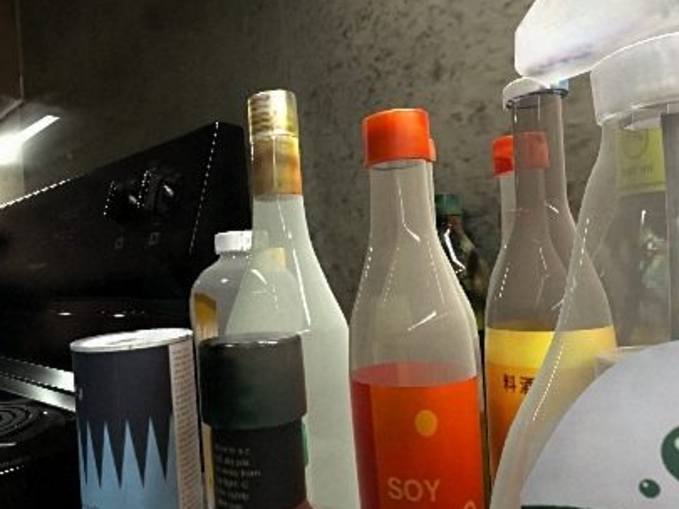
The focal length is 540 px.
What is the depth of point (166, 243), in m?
0.534
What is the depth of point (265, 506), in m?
0.161
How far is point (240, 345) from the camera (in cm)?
16.0
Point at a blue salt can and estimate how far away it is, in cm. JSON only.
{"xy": [121, 427], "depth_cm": 35.4}
